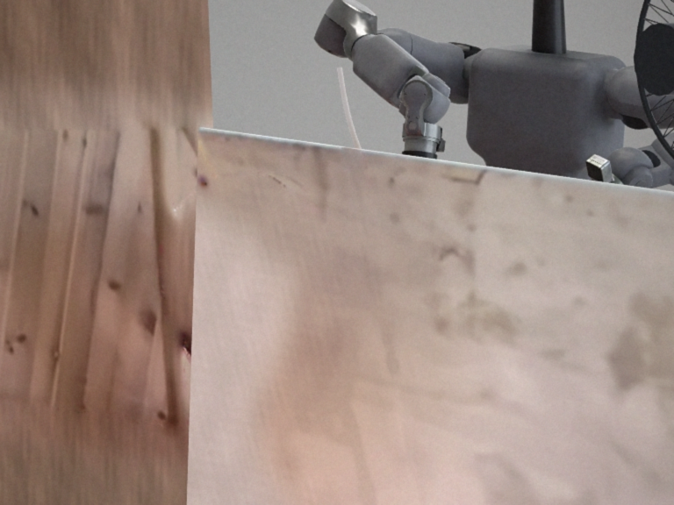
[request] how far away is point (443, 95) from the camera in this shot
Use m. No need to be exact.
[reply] Roughly 4.7 m from the viewpoint.
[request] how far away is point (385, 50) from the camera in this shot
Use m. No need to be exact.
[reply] Roughly 4.8 m from the viewpoint.
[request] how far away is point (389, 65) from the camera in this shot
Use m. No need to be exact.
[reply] Roughly 4.7 m from the viewpoint.
